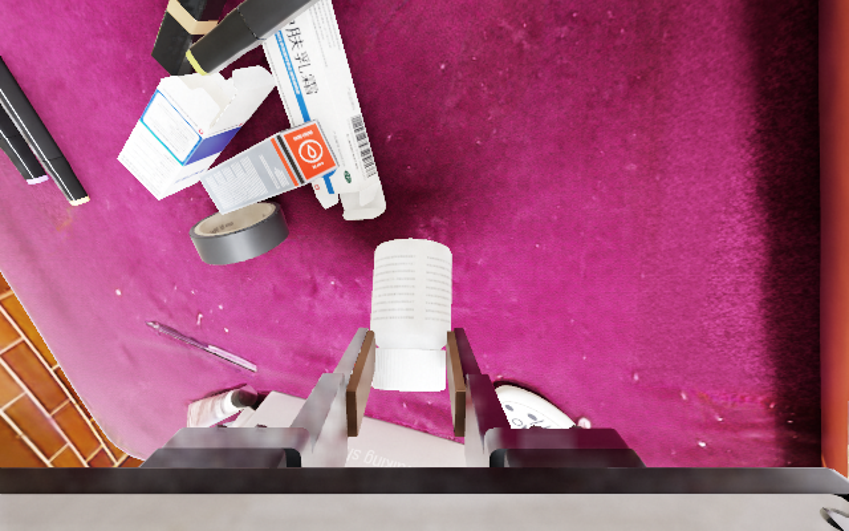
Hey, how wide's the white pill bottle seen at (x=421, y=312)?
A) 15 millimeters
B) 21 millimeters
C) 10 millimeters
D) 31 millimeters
D
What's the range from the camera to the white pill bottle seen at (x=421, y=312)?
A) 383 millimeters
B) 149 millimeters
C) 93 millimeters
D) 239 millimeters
B
